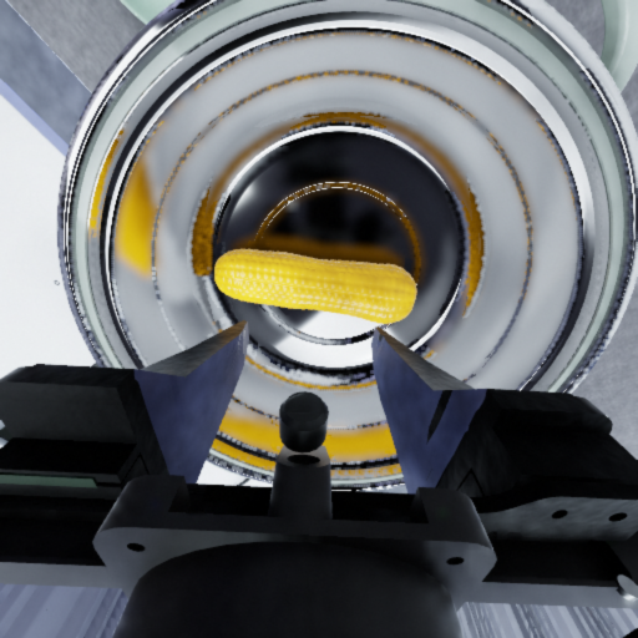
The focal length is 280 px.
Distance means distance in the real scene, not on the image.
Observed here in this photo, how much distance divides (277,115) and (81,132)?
9.1 centimetres

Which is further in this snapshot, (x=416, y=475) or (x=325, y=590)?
(x=416, y=475)

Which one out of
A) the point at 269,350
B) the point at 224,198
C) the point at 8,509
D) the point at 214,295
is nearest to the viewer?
the point at 8,509

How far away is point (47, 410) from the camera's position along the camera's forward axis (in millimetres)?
61

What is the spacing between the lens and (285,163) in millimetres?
168

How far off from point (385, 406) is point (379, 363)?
19 mm

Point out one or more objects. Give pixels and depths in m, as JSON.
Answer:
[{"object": "yellow corn", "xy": [355, 280], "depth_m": 0.171}]

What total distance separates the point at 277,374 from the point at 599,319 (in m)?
0.199

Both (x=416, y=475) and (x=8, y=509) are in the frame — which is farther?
(x=416, y=475)

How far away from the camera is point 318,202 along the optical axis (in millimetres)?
181

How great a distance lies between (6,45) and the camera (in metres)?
0.750

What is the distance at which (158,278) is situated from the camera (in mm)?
156

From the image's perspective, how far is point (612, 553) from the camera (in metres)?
0.060

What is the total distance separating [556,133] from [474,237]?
8.8cm

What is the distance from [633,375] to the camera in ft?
1.011

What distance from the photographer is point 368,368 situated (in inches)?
9.43

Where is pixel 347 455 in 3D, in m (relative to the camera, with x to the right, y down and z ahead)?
(0.019, 0.093, 0.191)

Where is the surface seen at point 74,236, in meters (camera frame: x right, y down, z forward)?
(-0.094, -0.032, 0.108)
